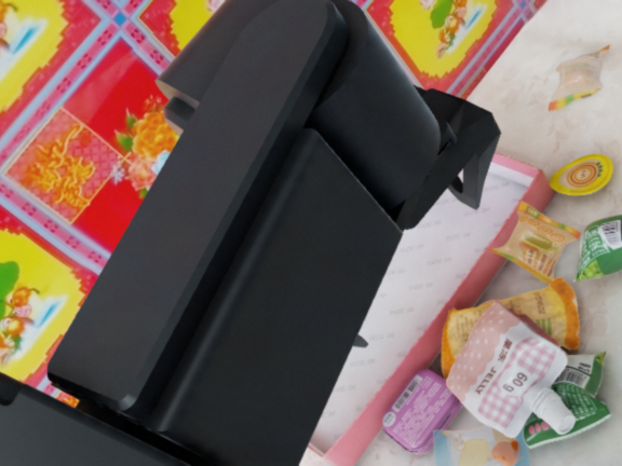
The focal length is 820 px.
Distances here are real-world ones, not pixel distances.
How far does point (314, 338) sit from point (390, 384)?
381 millimetres

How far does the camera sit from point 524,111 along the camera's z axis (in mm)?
751

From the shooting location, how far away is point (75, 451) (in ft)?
0.690

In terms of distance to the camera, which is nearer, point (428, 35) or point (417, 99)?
point (417, 99)

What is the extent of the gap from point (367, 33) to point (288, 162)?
5.3cm

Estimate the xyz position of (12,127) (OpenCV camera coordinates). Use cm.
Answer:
(-21.3, -7.5, 58.9)

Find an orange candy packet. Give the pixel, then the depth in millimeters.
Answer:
[539,240], 627 millimeters

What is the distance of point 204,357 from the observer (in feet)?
0.743

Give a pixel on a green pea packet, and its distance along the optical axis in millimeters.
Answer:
[598, 243], 578 millimeters

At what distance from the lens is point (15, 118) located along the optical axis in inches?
23.14

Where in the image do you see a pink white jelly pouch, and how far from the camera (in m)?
(521, 377), 0.543 m

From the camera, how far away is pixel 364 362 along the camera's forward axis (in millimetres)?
690

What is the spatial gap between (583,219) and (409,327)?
0.163m

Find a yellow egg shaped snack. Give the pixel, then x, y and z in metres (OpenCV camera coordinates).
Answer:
(569,180), at (0.205, -0.042, 0.654)

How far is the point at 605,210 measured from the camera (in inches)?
25.03

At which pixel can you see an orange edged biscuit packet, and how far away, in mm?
(562, 321), 576 mm

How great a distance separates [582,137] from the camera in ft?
2.261

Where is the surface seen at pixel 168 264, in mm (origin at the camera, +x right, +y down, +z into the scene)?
(-41, 9, 239)

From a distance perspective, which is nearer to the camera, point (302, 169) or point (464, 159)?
point (302, 169)

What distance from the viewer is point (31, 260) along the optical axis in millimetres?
628

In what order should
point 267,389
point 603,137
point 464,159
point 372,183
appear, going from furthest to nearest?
point 603,137 → point 464,159 → point 372,183 → point 267,389

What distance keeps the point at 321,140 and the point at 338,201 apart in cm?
2.1
